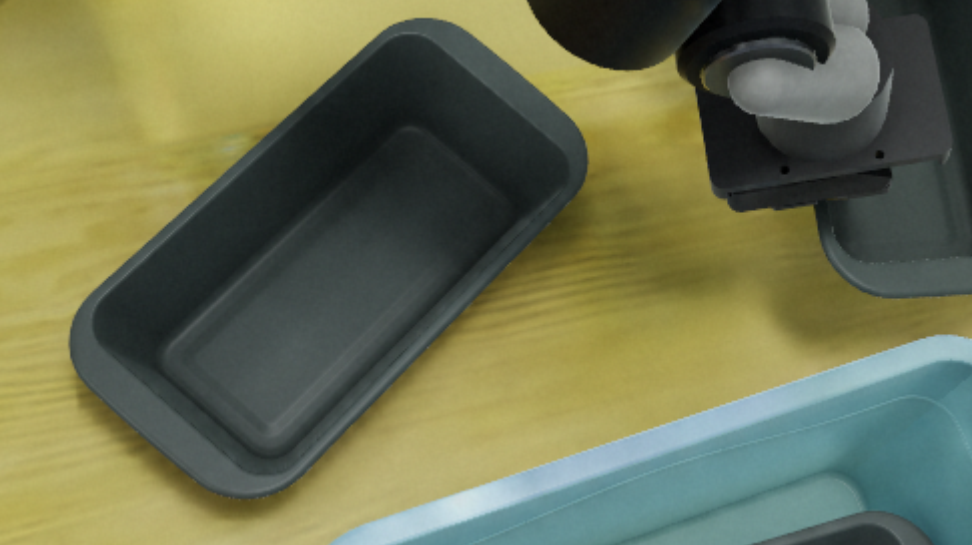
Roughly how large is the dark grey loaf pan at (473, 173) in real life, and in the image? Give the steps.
Real size ≈ 25.5 cm
Edge pixels: (142, 438), (512, 68)
Apparent size = √((512 - 142)² + (438 - 68)²) = 523 px
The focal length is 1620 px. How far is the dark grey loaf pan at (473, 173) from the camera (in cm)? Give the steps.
Distance = focal length · real size / apparent size = 1620 · 25.5 / 523 = 79.0 cm
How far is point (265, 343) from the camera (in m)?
0.810
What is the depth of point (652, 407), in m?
0.843
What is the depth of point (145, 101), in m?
0.841
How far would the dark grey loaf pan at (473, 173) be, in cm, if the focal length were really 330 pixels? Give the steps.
Distance = focal length · real size / apparent size = 330 · 25.5 / 523 = 16.1 cm
